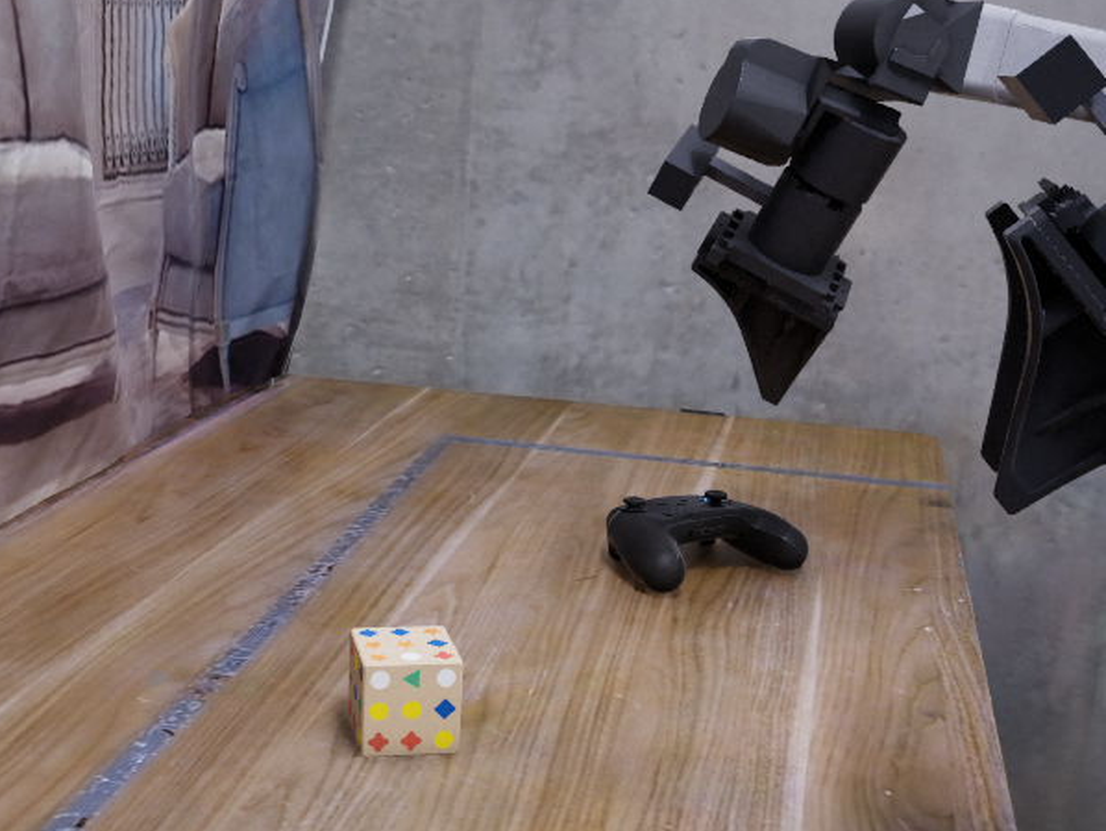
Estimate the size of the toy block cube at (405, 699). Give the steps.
Physical size ≈ 7.5 cm
Edge pixels: (405, 627), (405, 754)
Apparent size = 754 − 627 = 127 px
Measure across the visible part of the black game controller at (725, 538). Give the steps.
Physical size ≈ 15.1 cm
Edge pixels: (608, 547), (802, 533)
Apparent size = √((802 − 608)² + (547 − 533)²) = 195 px
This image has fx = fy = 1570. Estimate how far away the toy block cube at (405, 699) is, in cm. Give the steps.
Depth = focal length × physical size / apparent size = 1570 × 7.5 / 127 = 92.7 cm
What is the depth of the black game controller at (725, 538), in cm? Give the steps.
Depth = focal length × physical size / apparent size = 1570 × 15.1 / 195 = 121.6 cm
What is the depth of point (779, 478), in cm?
148.6
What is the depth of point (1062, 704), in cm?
170.6
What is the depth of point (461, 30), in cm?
174.8
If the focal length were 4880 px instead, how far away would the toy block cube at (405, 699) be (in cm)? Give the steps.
Depth = focal length × physical size / apparent size = 4880 × 7.5 / 127 = 288.2 cm
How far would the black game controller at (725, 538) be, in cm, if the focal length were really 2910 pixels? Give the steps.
Depth = focal length × physical size / apparent size = 2910 × 15.1 / 195 = 225.3 cm
